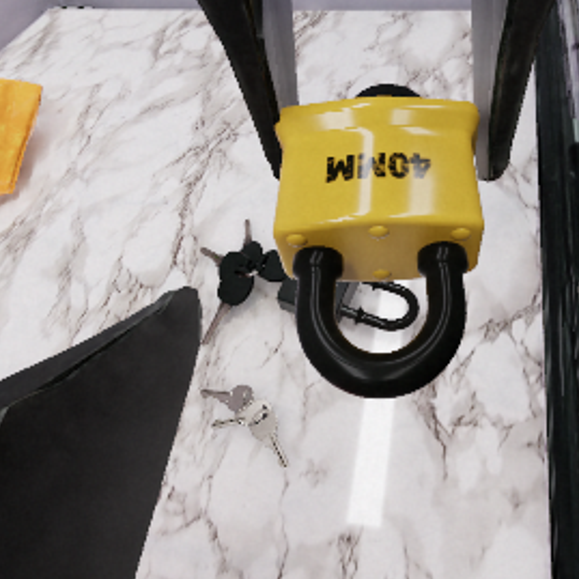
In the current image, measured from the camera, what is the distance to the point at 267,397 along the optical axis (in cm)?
41.0

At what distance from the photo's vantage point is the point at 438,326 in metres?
0.101

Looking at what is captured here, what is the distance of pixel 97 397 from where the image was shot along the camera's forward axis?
118 mm

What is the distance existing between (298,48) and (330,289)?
23.25 inches

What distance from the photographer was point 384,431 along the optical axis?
0.376 m

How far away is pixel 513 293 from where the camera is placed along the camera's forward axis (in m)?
0.394

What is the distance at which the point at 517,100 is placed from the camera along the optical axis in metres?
0.108

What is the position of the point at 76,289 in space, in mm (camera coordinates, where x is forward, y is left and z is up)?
(503, 166, 14)

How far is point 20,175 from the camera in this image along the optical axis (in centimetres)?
60.1

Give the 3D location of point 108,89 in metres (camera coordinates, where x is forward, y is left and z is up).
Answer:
(0.654, 0.209, 0.250)

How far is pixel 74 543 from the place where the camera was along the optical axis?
115 millimetres
